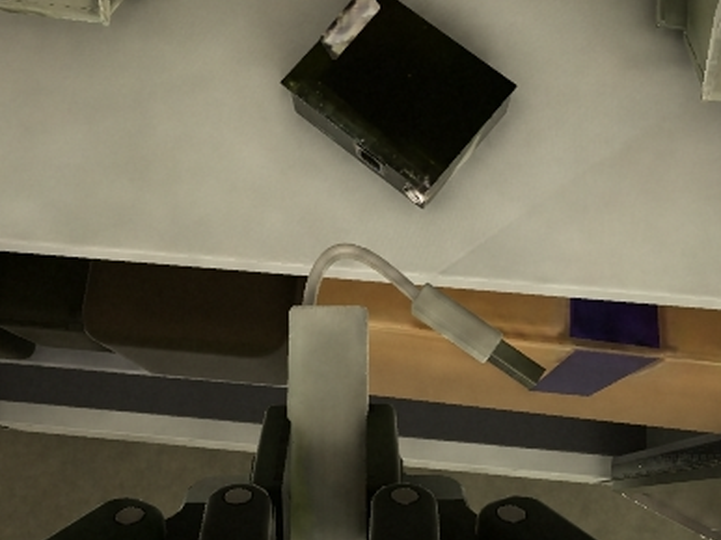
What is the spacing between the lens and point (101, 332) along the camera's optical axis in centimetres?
65.1

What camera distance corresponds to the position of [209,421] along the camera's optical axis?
4.176 ft

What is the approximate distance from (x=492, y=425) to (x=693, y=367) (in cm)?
72.8

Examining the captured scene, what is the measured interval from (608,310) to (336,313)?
1.095 ft

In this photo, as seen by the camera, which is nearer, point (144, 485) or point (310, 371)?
point (310, 371)

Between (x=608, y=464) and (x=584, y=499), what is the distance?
17.5cm

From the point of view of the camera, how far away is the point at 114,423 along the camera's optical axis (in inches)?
50.26

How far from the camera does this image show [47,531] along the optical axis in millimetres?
1411

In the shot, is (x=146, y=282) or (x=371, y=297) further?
(x=146, y=282)

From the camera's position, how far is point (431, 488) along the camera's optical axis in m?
0.18

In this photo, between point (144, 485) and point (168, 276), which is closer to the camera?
point (168, 276)

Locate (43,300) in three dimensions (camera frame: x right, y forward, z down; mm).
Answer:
(-240, 720, 23)

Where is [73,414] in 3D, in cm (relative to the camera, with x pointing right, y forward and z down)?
(-38.4, 128.1, 19.3)

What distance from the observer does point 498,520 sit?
0.16 m

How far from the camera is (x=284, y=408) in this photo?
0.692 ft

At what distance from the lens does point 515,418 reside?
4.084 feet

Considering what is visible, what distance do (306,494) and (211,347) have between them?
45.7cm
